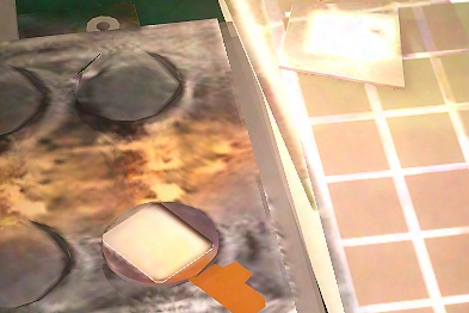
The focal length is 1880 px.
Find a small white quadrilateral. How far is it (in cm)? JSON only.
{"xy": [366, 34], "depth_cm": 74.6}
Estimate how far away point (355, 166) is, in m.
0.690
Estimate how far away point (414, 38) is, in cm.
74.8
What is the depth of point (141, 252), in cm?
66.1
